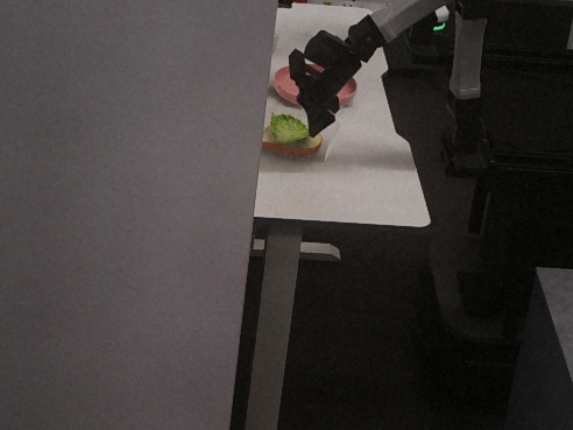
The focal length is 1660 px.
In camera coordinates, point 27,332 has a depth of 358 cm.
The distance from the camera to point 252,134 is 338 cm.
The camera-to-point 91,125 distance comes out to 334 cm.
